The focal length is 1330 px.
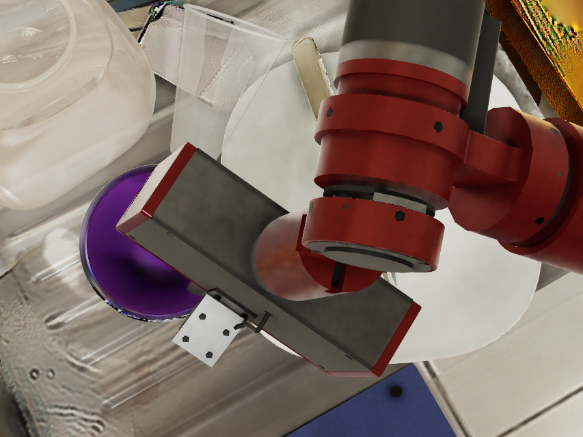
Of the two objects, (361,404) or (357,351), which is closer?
(357,351)

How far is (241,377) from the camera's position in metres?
0.927

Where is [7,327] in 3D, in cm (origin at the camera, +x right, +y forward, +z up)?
(-19.7, 92.1, -7.5)

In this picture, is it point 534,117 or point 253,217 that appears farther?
point 253,217

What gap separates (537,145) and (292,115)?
39.6 cm

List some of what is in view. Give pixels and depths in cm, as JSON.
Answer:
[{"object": "clear plastic cup", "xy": [207, 72], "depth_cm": 89.0}]

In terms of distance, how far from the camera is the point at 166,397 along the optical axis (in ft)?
3.023

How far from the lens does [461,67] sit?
54.5 centimetres

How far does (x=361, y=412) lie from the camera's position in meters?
1.814

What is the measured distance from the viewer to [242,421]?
0.916 metres

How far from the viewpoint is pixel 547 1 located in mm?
1020

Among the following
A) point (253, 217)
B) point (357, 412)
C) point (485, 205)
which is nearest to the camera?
point (485, 205)

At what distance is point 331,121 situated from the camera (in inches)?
21.25

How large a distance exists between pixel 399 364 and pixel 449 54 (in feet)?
1.393

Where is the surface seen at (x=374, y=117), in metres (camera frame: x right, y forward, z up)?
(0.033, 0.528, 0.040)

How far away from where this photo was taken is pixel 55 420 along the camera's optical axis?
2.998 feet

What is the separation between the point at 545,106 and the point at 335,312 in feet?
1.533

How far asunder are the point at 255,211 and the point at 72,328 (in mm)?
297
